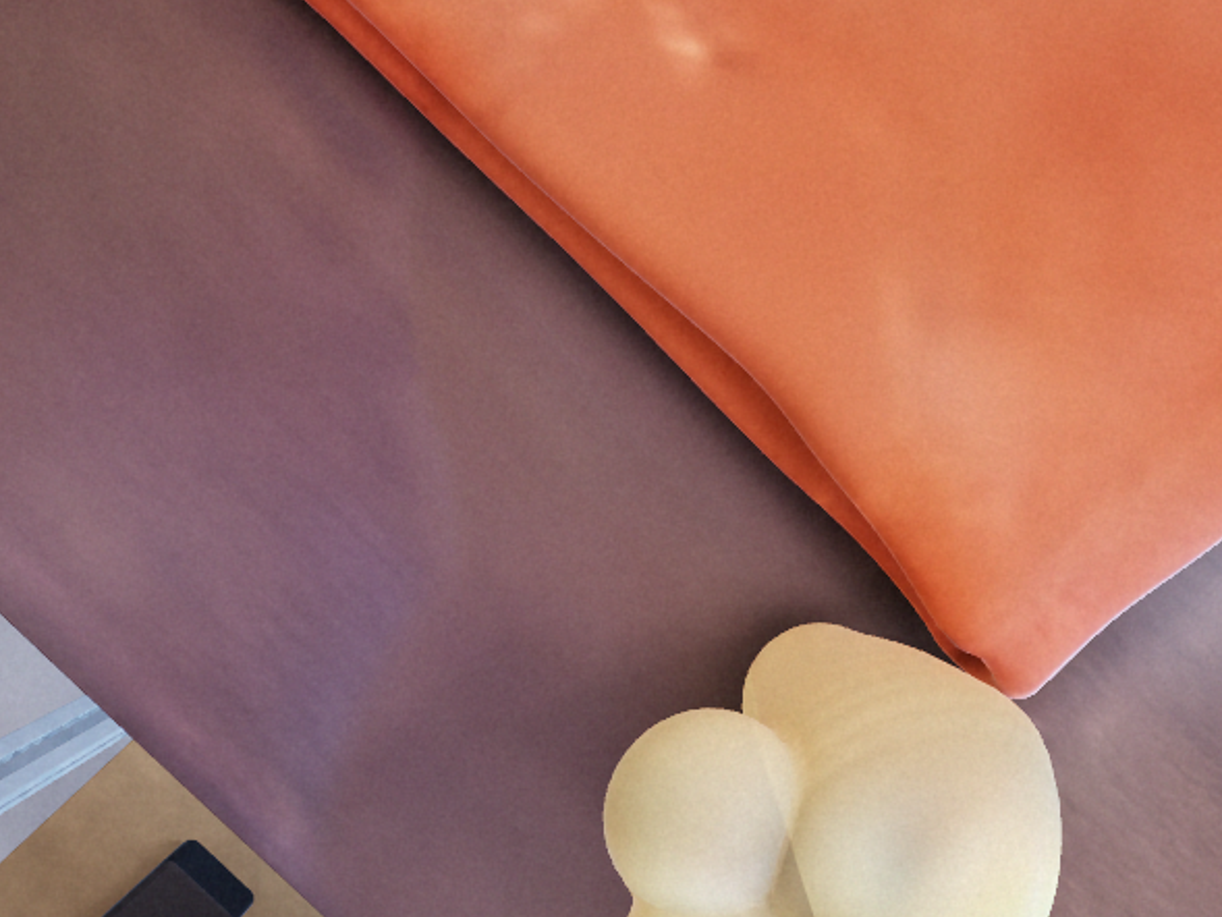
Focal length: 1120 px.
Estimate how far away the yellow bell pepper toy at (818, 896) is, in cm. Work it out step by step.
True size ≈ 4.2 cm
Opposite edges: (630, 909), (1057, 881)
Size in pixels = sqrt((1057 - 630)^2 + (909 - 881)^2) = 428 px
Depth = focal length * true size / size in pixels = 1120 * 4.2 / 428 = 11.0 cm
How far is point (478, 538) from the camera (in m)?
0.150
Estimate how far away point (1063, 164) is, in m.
0.127
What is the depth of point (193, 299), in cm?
14.3
